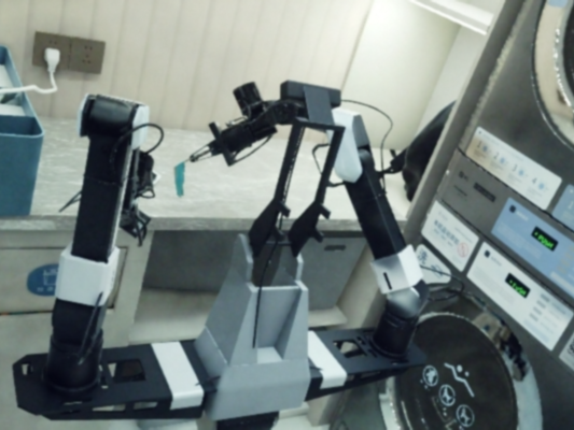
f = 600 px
The distance from the camera to the blue storage box at column 15, row 144 is 109 centimetres.
In this image, the depth of pixel column 509, row 163 is roughly 141 centimetres.
Between pixel column 544, row 342 and the wall sockets at column 80, row 56, the one that comes first in depth is pixel column 544, row 342.
In the real scene, pixel column 128, row 391 and the blue storage box at column 15, row 144 are separated by 49 centimetres, point to point.
The camera is separated from pixel column 463, row 273 by 152 centimetres.
